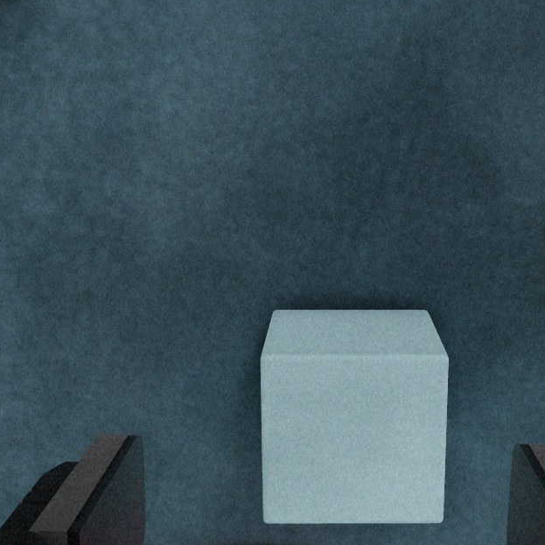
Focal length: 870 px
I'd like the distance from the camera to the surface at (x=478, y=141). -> 7.5 in.
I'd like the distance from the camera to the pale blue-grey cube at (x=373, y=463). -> 6.6 in.
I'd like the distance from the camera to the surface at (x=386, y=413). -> 6.5 in.
